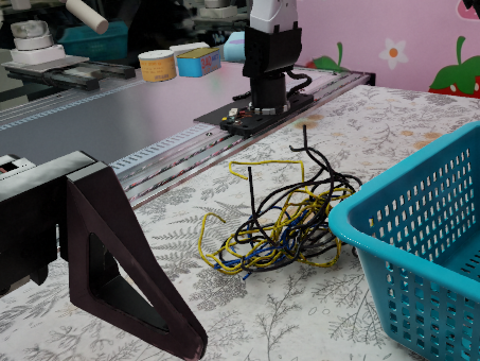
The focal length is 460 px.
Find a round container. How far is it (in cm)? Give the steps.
Pixel: (156, 62)
Edges: (141, 68), (174, 63)
Apparent size = √((174 − 141)² + (68 − 63)²) = 33 px
Real size ≈ 7.7 cm
Depth = focal length × real size / apparent size = 460 × 7.7 / 33 = 107.3 cm
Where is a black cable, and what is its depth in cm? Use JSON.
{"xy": [280, 190], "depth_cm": 43.2}
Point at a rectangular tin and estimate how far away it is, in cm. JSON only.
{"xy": [203, 56], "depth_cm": 107.8}
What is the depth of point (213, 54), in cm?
111.1
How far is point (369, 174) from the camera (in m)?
0.606
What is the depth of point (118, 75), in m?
1.144
